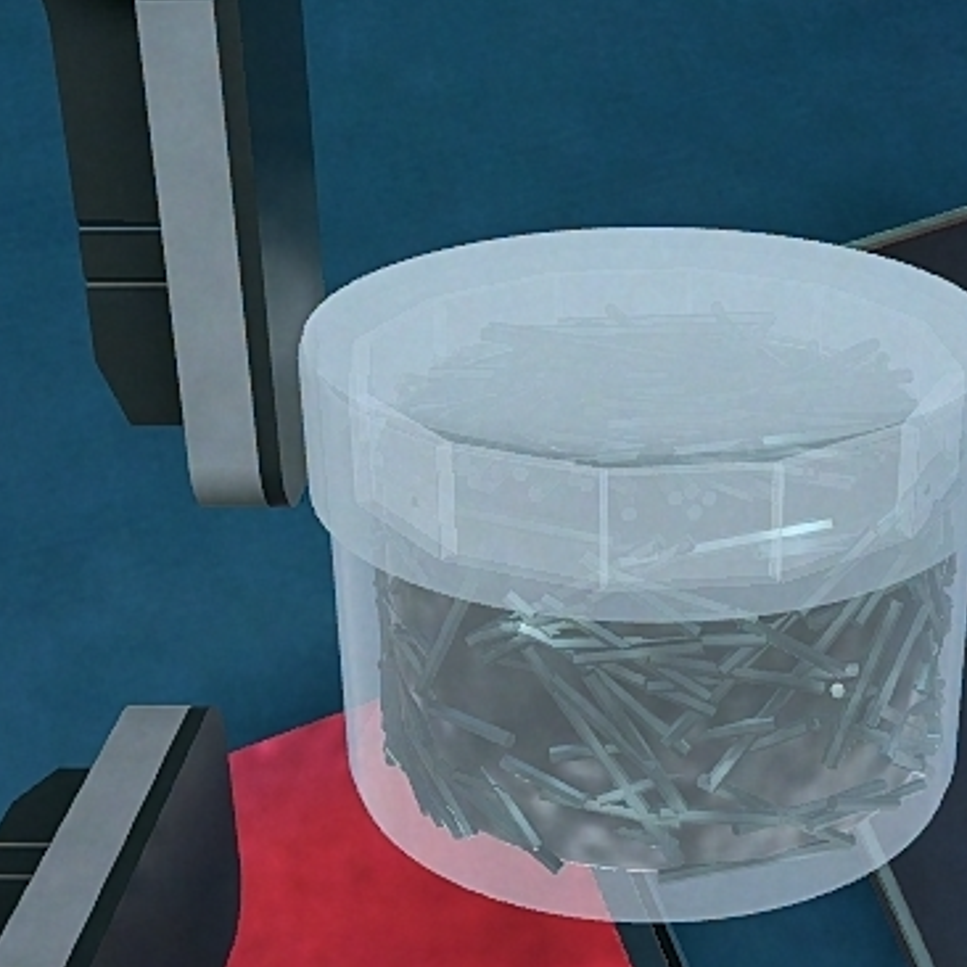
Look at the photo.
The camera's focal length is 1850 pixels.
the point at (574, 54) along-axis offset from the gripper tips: 8 in
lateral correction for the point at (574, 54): left
